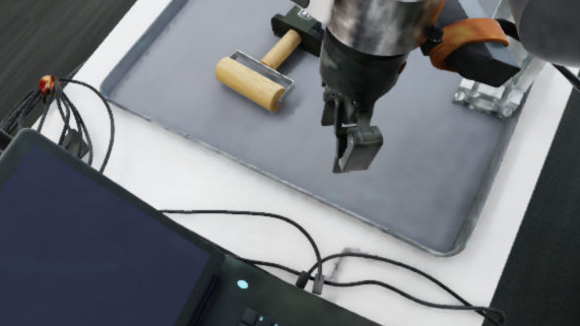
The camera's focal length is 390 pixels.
the cable at (x=502, y=320) camera range: 48 cm
distance camera to the spot at pixel (x=93, y=301): 33 cm
the spot at pixel (x=193, y=86) distance from lens: 67 cm
estimated depth of the spot at pixel (x=443, y=283): 49 cm
true distance the cable at (x=502, y=320) to the spot at pixel (x=575, y=94): 121 cm
direct distance the spot at pixel (x=128, y=256)–the spot at pixel (x=397, y=282): 33 cm
camera depth of the spot at pixel (x=397, y=282): 49 cm
